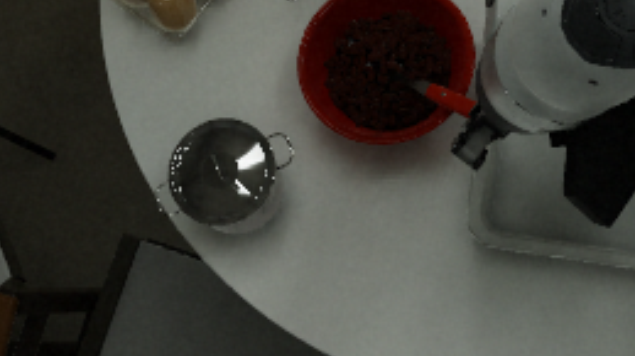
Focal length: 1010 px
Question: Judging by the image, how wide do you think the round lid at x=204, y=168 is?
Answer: 98 millimeters

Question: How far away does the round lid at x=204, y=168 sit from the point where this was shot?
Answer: 918 millimeters

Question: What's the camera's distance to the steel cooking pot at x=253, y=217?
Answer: 928 millimeters

